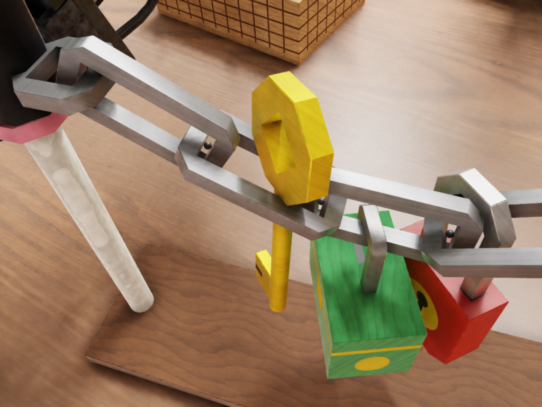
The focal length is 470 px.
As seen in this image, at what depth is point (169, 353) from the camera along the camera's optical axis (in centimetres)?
25.5

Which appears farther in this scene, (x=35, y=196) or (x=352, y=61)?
(x=352, y=61)

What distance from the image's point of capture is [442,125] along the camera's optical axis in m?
0.367

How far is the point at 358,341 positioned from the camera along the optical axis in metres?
0.156

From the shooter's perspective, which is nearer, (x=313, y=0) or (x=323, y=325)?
(x=323, y=325)

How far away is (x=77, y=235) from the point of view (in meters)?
0.319

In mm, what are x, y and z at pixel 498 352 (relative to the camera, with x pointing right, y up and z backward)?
(120, -78, -246)

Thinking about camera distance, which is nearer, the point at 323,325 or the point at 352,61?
the point at 323,325

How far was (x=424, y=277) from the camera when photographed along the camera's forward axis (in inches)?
6.93

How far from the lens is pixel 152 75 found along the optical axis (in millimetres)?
133

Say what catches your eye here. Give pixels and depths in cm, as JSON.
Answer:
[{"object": "green box", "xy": [389, 336], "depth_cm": 15.6}, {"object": "chain", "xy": [61, 88], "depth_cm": 13.2}, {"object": "key", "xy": [290, 165], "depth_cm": 14.4}]

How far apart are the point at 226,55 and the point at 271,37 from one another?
48 mm

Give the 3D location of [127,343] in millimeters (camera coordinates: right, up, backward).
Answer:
(-79, -78, -259)

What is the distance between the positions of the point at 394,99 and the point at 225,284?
216mm

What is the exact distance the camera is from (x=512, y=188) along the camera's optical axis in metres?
0.326

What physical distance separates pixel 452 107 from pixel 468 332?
0.259 meters

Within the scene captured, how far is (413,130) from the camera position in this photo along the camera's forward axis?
366mm

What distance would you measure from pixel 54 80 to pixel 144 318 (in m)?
0.159
